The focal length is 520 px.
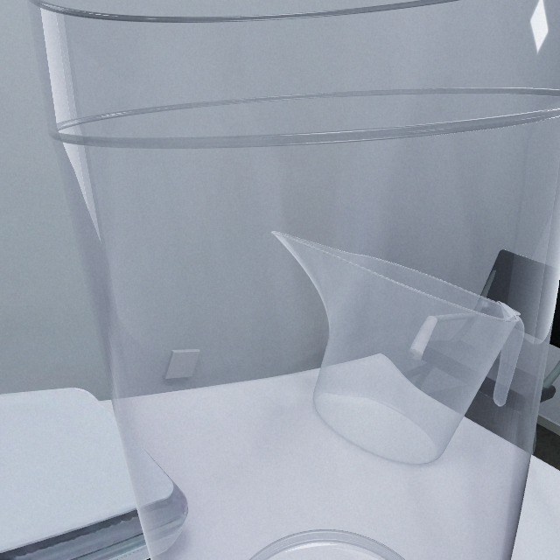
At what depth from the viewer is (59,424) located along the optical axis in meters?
0.28

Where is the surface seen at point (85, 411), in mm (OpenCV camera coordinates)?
(-110, 74, 294)

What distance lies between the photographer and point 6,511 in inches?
8.22

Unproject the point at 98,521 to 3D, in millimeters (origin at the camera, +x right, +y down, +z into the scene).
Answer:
(-77, 102, 221)

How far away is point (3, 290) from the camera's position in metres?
1.02

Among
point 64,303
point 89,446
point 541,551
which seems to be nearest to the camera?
point 89,446

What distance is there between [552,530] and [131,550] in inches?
13.14

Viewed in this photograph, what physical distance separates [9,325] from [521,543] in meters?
0.99

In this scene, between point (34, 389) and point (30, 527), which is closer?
point (30, 527)

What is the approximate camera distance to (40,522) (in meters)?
0.21

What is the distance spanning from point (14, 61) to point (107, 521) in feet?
2.91

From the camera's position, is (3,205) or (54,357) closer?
(3,205)

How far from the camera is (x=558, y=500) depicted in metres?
0.46

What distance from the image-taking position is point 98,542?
0.22m

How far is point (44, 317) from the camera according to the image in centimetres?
109.6

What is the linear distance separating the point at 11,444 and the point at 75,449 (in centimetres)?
2.9

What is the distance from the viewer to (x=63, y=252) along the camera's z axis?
1071mm

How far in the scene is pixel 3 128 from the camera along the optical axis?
0.91m

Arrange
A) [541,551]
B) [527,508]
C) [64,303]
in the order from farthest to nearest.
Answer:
[64,303], [527,508], [541,551]

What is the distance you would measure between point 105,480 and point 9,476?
1.62 inches

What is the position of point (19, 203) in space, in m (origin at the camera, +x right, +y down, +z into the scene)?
(-0.485, -0.143, 0.974)

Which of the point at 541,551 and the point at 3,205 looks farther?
the point at 3,205

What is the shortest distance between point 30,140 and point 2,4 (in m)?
0.22
